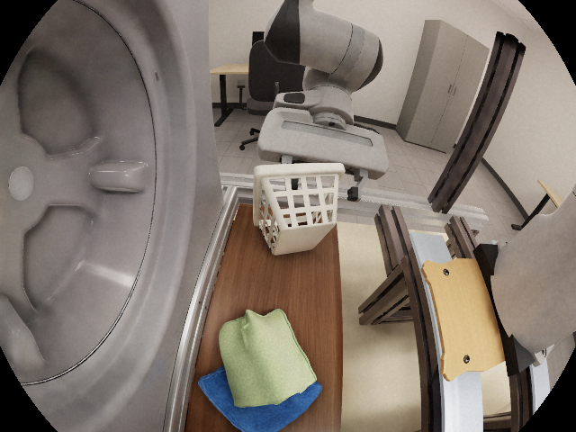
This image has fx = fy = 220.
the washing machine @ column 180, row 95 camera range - 15.6 cm.
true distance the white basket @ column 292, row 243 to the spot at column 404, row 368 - 33.6 cm.
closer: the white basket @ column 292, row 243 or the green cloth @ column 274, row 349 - The green cloth.
